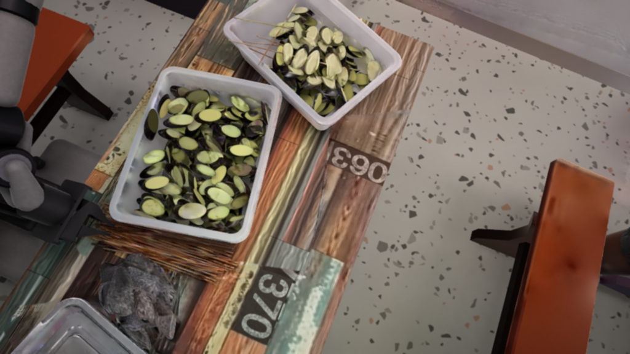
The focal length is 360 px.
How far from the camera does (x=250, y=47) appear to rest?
842 mm

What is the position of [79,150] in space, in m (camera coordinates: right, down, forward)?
(-0.822, -0.091, 1.267)

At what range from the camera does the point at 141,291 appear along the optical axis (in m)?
0.624

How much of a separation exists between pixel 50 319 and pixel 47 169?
0.818 metres

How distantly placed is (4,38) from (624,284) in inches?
71.72

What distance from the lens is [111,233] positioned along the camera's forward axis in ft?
2.238

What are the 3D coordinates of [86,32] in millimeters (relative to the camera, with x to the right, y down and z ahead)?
(-738, -466, 1173)

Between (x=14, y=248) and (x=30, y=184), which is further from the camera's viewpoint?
(x=14, y=248)

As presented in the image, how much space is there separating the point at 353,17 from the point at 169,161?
49.0cm

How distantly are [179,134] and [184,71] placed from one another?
0.407ft

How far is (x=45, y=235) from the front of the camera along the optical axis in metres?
0.572

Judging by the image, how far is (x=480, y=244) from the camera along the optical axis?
4.772 ft

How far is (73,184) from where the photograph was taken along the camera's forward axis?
0.605 m

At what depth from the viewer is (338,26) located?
828 mm

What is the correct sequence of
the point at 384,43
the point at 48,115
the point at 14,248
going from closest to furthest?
the point at 384,43 < the point at 14,248 < the point at 48,115

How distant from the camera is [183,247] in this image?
0.685 meters

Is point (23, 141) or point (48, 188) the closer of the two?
point (23, 141)

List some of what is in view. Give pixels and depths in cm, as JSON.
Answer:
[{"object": "crumpled grey rag", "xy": [141, 281], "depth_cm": 63.9}, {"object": "eggplant slice", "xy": [212, 114], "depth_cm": 71.7}]
